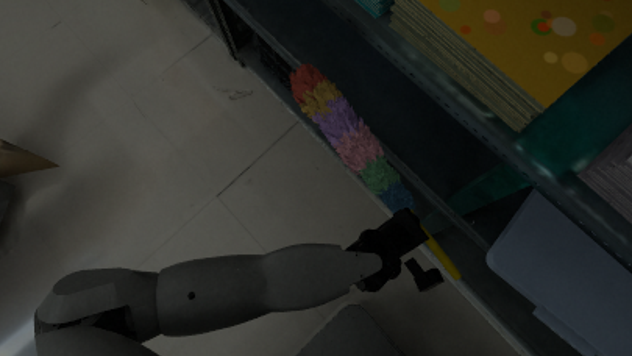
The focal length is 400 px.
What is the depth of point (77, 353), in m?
0.46
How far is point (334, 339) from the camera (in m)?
1.16
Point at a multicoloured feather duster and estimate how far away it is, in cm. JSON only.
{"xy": [319, 102], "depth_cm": 87.9}
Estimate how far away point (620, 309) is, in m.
0.84
